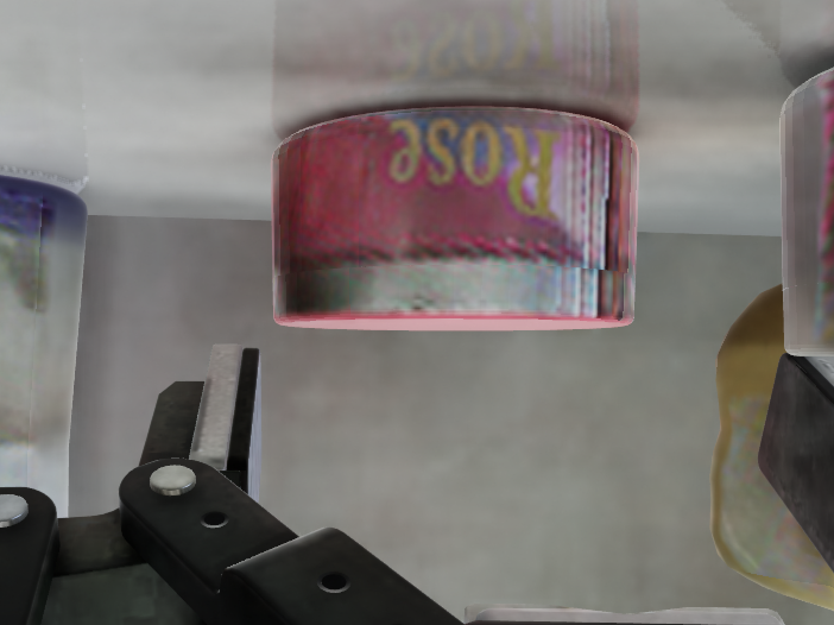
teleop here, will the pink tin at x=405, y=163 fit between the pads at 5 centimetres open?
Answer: Yes
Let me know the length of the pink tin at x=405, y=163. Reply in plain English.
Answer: close to 6.2 centimetres
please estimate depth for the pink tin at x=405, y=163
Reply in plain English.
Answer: Estimated at 15.9 centimetres.
